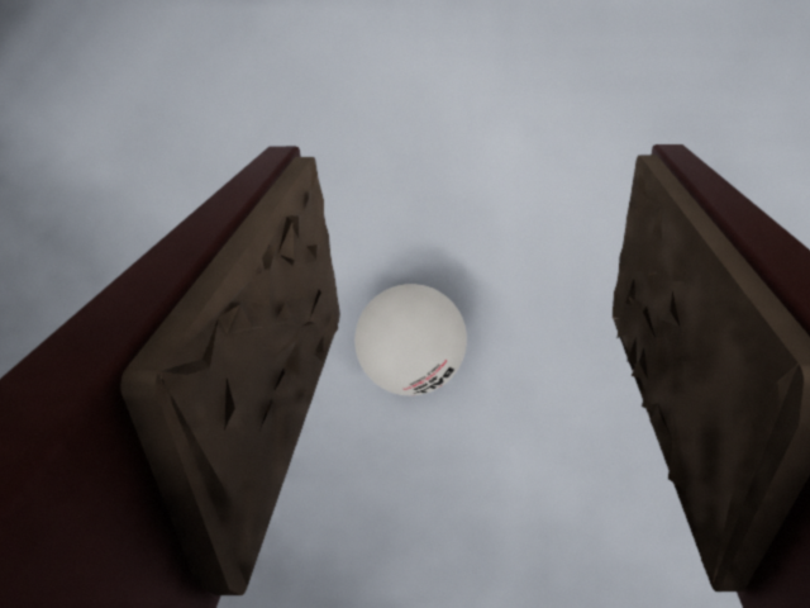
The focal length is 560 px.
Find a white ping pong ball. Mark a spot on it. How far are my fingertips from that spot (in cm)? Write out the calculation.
Where the fingertips would meet: pixel (475, 241), depth: about 7.0 cm
White ping pong ball: pixel (424, 343), depth: about 18.4 cm
Ahead = object depth - fingertip depth = 18.4 - 7.0 = 11.4 cm
Right of the fingertips: about -1.6 cm
Down from the fingertips: about 2.1 cm
Straight-line distance = sqrt(ahead^2 + right^2 + down^2) = sqrt(11.4^2 + (-1.6)^2 + 2.1^2) = 11.7 cm
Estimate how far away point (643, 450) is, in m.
0.242
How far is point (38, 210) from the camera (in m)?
0.210
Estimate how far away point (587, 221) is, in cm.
21.1
